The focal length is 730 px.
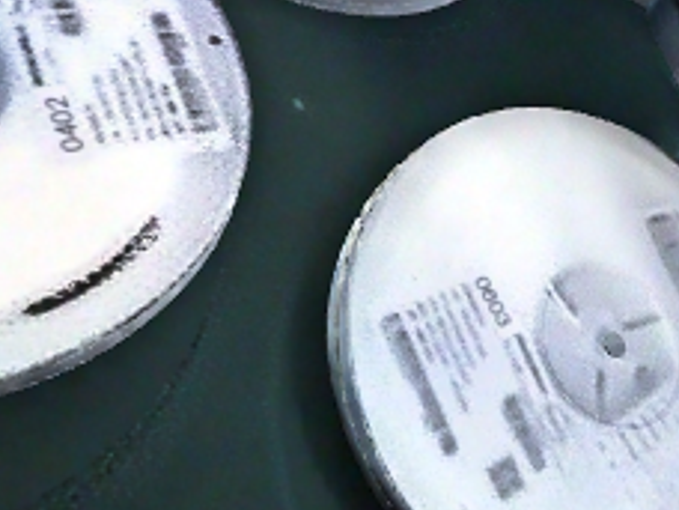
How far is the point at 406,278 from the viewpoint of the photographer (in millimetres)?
212

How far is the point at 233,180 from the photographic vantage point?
224mm

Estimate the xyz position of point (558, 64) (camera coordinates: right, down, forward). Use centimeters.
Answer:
(9.4, -7.9, 30.1)

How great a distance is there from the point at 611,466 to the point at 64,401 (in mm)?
150

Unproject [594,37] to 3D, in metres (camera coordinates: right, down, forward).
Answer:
(0.114, -0.095, 0.314)

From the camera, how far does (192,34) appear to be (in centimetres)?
24.1

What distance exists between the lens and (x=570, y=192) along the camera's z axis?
0.796 ft

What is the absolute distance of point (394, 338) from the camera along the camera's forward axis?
0.666ft

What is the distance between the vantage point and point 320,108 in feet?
0.85

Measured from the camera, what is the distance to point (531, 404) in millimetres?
205

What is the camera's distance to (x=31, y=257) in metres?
0.20

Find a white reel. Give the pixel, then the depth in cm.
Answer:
[635,493], 20.2 cm

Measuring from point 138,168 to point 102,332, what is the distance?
4.8 centimetres
